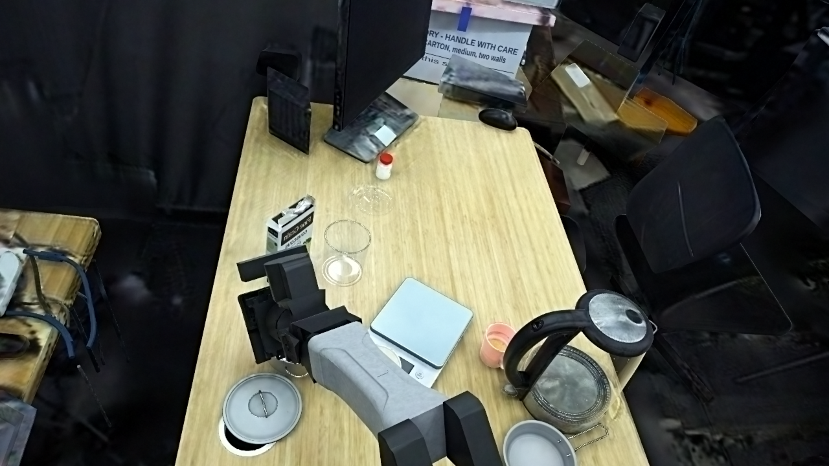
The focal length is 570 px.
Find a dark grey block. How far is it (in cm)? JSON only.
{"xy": [509, 90], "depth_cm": 167.4}
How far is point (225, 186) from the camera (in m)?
2.060
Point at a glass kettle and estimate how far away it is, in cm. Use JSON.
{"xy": [602, 336], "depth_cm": 83.1}
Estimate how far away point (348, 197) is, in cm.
127.4
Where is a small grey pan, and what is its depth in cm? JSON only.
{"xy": [546, 439], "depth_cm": 95.1}
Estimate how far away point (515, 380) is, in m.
0.939
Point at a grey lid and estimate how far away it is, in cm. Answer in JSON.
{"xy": [250, 404], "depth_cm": 88.7}
